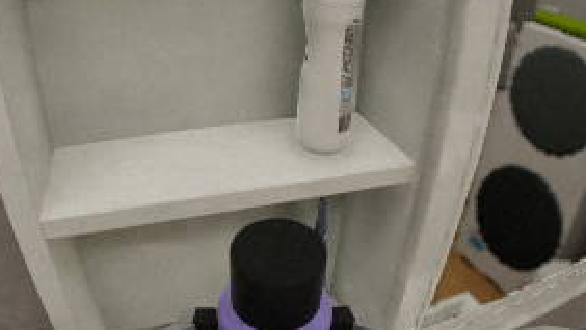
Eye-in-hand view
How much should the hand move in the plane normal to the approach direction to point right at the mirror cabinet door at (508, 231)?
It's 9.1 in to the right and 0.8 in down in the gripper's frame.

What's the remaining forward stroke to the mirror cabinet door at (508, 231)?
Approx. 7.8 in.

